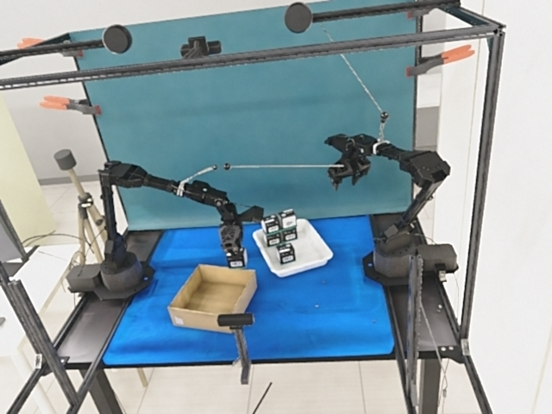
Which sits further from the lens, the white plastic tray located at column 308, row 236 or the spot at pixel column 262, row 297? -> white plastic tray located at column 308, row 236
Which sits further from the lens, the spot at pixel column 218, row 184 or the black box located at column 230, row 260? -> spot at pixel column 218, row 184
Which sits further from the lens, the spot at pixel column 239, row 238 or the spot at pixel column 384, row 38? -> spot at pixel column 239, row 238
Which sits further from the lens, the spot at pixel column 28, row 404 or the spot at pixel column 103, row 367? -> spot at pixel column 28, row 404
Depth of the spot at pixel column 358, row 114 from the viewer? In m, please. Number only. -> 1.66
